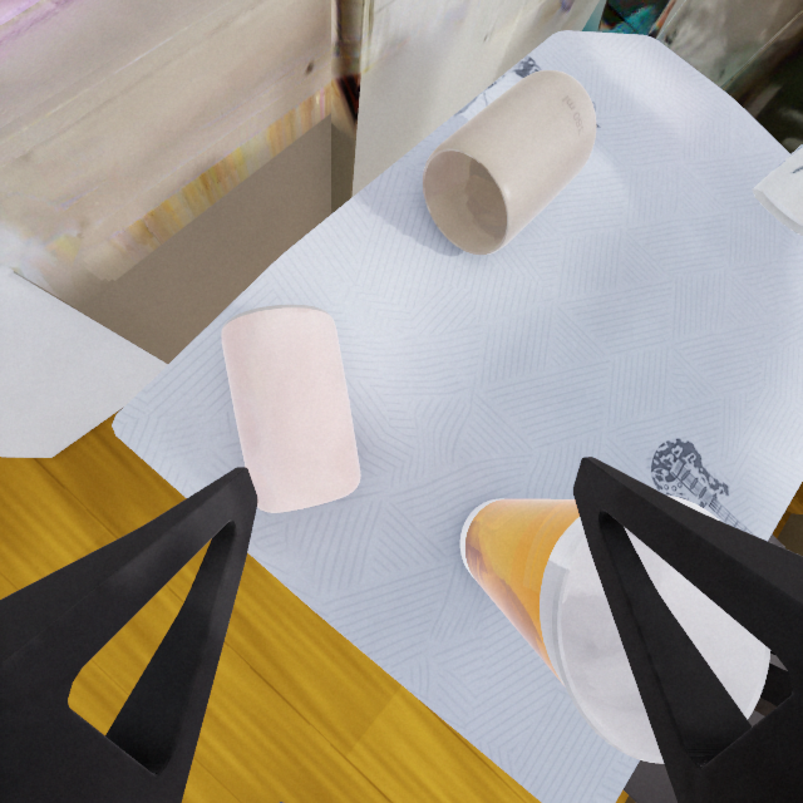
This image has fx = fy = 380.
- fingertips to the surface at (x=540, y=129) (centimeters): 23.4
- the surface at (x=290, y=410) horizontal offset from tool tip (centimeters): left 5.9
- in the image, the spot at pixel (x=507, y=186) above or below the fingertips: above
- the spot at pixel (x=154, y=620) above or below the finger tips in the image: below
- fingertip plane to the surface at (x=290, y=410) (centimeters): 7.6
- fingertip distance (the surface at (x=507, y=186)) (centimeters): 19.5
